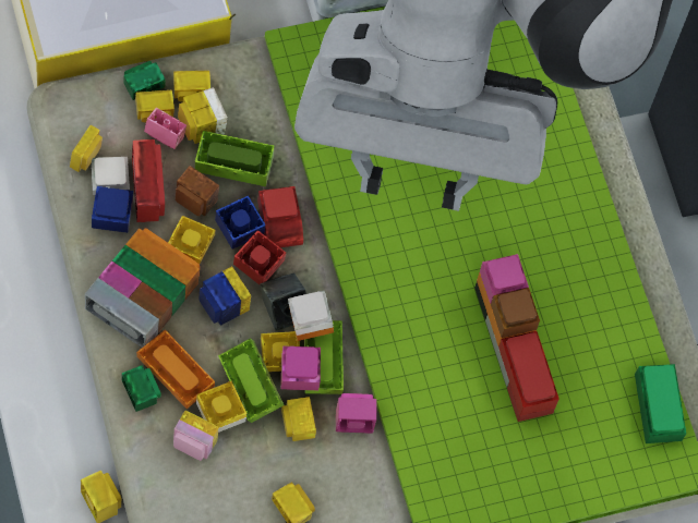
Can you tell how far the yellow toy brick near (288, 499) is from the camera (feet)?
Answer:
7.2 feet
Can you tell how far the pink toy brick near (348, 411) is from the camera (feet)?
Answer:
7.3 feet
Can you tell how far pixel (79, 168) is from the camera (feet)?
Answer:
7.6 feet
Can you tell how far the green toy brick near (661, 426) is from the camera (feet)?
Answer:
7.4 feet
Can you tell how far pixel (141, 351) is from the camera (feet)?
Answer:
7.4 feet
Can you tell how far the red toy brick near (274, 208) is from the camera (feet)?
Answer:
7.6 feet
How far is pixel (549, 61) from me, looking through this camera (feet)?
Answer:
6.6 feet
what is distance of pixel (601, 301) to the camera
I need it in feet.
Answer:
7.6 feet
